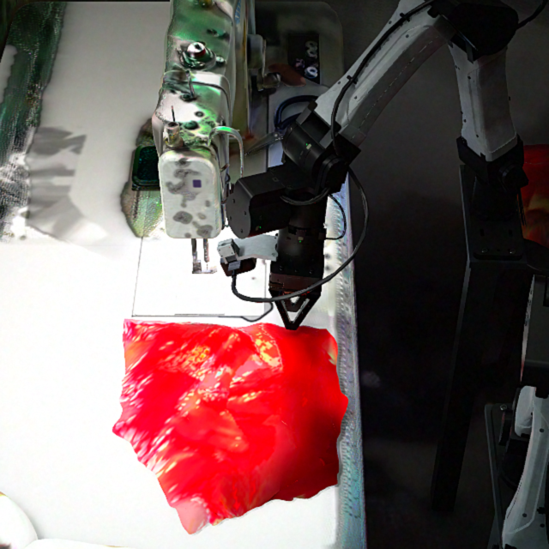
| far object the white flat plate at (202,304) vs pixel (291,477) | The white flat plate at (202,304) |
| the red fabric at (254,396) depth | 1.46 m |
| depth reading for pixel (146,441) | 1.43 m |
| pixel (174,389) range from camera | 1.47 m |
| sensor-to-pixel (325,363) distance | 1.51 m |
